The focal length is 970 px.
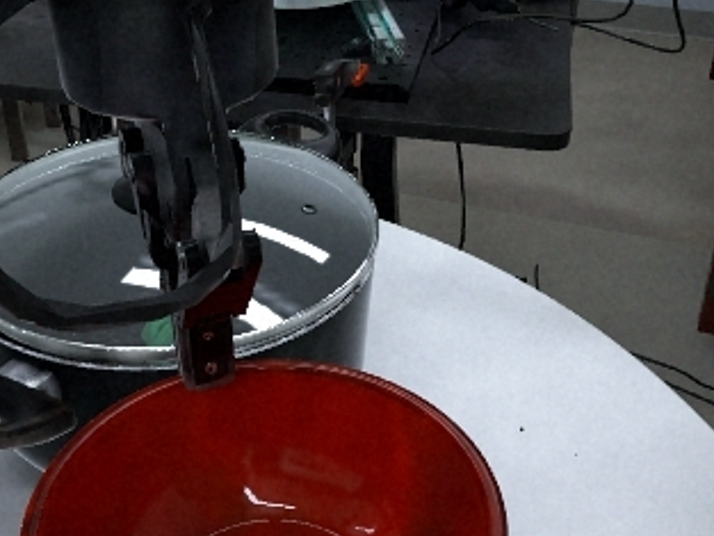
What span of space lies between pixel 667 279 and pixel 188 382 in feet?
6.16

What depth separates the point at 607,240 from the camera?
2.25m

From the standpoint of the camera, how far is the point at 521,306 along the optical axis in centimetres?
69.8

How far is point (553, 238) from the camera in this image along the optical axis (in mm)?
2244

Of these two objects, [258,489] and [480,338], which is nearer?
[258,489]

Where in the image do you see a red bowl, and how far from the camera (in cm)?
[204,509], 38.7 cm

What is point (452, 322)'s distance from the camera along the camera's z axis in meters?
0.68

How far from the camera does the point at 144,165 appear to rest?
321 mm

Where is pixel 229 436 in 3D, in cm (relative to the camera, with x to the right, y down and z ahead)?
(-5.2, 6.9, 39.4)

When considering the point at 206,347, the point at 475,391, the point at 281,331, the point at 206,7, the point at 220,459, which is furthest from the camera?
the point at 475,391

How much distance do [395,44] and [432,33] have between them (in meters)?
0.13

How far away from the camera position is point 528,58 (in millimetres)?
960

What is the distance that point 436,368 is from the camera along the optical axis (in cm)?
63.4

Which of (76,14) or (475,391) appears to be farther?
(475,391)

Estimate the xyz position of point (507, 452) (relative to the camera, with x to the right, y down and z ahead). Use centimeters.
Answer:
(8.6, 10.7, 57.0)

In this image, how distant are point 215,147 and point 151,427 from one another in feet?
0.56

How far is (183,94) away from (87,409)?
22.6 cm

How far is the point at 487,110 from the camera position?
0.84 meters
